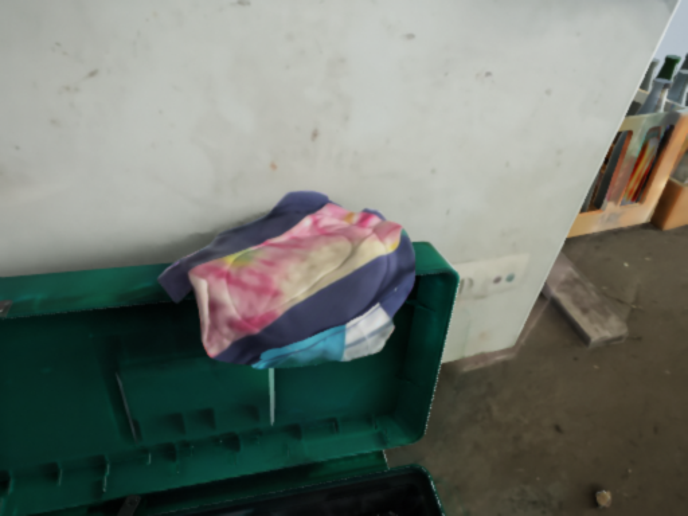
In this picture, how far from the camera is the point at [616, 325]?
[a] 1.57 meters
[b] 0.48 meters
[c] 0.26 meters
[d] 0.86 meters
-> d
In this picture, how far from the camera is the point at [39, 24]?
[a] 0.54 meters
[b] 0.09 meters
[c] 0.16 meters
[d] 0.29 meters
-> d
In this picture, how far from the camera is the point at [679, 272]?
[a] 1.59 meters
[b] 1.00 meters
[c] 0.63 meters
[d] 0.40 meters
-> b
